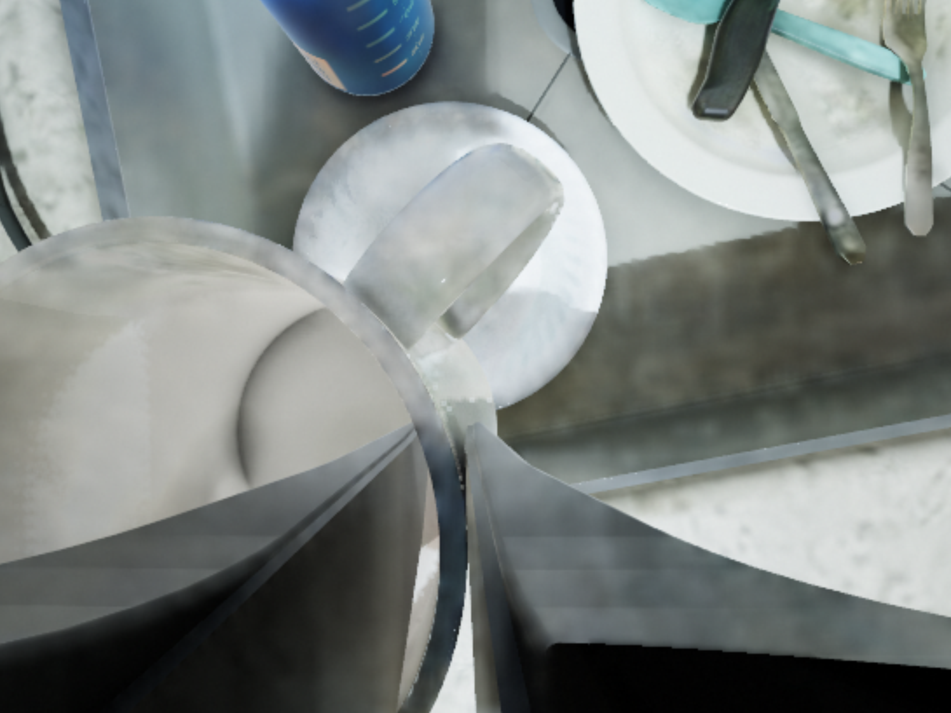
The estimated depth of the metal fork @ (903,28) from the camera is 33.6 cm.
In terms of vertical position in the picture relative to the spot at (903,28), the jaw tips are further down.
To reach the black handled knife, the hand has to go right.
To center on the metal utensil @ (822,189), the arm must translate right.
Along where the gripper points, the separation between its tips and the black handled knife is 30.2 cm.
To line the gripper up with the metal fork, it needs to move 26.4 cm to the right.
